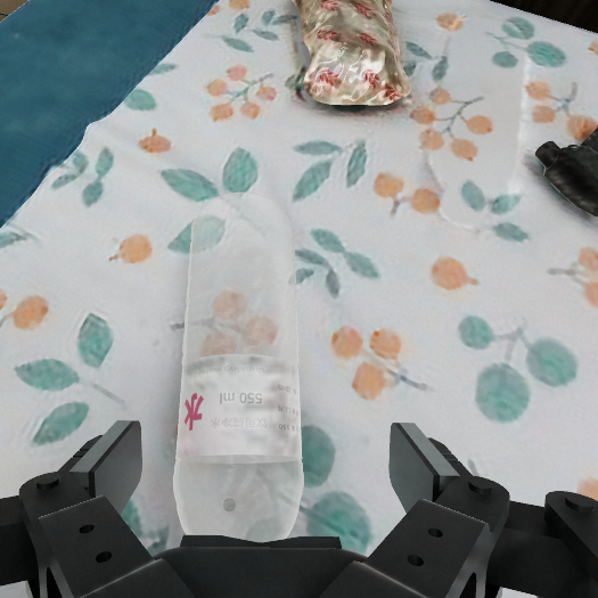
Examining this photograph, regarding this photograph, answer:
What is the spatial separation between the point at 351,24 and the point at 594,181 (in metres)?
0.217

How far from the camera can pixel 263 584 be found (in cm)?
6.8

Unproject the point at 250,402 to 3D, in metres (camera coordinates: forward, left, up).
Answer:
(0.181, 0.022, -0.046)

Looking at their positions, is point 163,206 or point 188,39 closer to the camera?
point 163,206

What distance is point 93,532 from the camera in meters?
0.069

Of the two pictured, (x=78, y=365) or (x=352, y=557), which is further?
(x=78, y=365)

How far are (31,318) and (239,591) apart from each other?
0.250 m

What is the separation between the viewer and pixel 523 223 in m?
0.314

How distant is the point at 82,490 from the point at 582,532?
10.4 cm

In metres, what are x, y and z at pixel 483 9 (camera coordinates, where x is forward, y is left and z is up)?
(0.421, -0.174, 0.277)

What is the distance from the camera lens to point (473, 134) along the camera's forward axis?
349 mm

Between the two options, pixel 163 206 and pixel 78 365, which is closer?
pixel 78 365

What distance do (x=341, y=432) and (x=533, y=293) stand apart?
0.162 m

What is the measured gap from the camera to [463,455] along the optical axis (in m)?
0.241

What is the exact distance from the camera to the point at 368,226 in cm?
30.3

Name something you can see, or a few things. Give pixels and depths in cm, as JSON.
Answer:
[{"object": "translucent bottle", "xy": [254, 497], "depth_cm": 16.6}, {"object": "shiny snack packet", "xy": [341, 60], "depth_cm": 33.2}]

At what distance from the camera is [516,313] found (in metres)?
0.283

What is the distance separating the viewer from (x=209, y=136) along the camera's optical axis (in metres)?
0.328
